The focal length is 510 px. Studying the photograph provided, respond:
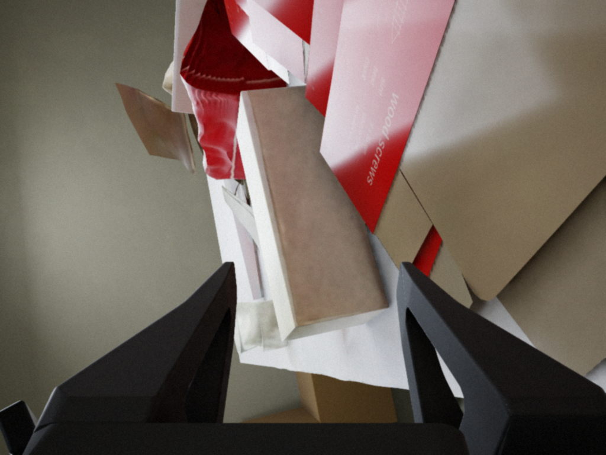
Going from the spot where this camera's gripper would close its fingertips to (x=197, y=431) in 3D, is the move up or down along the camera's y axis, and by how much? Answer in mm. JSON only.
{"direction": "down", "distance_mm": 17}

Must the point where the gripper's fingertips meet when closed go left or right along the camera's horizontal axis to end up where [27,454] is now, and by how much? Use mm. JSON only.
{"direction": "left", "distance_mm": 47}

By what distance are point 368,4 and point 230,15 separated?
1.060 feet

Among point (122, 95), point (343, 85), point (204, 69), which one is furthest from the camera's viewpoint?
point (122, 95)

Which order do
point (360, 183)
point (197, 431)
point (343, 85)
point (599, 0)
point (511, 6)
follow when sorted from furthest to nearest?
point (360, 183)
point (343, 85)
point (511, 6)
point (599, 0)
point (197, 431)

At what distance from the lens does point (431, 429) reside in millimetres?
80

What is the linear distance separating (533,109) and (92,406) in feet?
0.626

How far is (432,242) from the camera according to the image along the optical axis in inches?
12.49

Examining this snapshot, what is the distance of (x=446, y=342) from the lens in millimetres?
113

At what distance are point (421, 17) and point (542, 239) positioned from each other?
0.124 meters

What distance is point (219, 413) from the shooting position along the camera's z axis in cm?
13.8

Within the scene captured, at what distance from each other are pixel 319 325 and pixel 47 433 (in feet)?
1.166

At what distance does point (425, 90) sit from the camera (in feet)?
0.893

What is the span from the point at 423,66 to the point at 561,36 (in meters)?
0.090

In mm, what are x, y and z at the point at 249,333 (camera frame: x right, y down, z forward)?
(-92, 181, 869)

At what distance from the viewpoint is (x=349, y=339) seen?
1.811ft

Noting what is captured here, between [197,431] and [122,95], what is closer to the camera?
[197,431]

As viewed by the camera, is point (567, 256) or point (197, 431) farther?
point (567, 256)

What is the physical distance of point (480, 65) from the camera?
225 mm

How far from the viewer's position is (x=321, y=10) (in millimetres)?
352

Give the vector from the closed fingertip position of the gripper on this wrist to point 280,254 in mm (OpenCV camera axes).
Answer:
(-23, 7, 263)

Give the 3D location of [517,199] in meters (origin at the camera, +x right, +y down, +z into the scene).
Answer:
(0.096, -0.012, 0.226)

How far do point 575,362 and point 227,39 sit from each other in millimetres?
559

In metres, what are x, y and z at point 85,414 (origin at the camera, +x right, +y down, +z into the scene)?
(-0.035, 0.030, 0.082)

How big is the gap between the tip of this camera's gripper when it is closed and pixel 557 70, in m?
0.119

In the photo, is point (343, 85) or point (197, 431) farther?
point (343, 85)

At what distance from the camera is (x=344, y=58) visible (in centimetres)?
34.0
